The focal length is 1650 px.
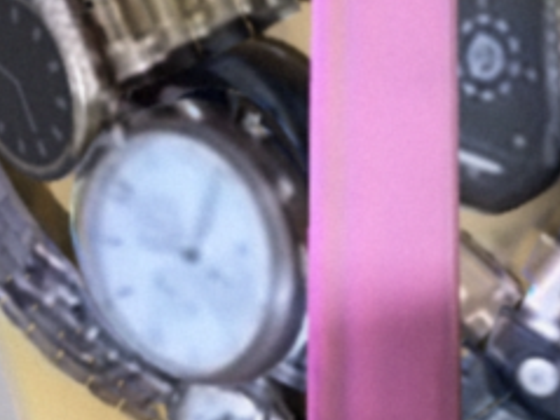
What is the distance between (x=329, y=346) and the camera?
0.121 meters

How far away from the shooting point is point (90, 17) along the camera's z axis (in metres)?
0.267

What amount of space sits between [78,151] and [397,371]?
16.0cm

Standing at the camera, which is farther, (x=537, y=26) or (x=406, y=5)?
(x=537, y=26)

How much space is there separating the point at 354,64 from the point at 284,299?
0.145m

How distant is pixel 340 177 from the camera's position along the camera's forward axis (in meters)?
0.120

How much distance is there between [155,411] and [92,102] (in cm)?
6.4

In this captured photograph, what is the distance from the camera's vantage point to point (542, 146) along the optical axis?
25.1 cm

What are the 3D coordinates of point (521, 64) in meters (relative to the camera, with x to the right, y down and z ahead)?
(0.036, -0.022, 0.248)

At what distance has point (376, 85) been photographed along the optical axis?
119mm

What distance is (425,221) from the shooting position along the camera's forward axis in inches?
4.73

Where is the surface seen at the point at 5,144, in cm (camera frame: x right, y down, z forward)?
(-4.8, -1.1, 29.0)

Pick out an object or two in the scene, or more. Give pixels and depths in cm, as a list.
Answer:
- large white-faced watch (155,235): 27.2 cm
- gold watch (22,31): 27.5 cm
- long pink strip (394,360): 12.1 cm

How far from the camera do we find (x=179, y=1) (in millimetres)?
265

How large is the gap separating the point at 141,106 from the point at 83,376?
0.054m

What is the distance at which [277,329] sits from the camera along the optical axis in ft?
0.869
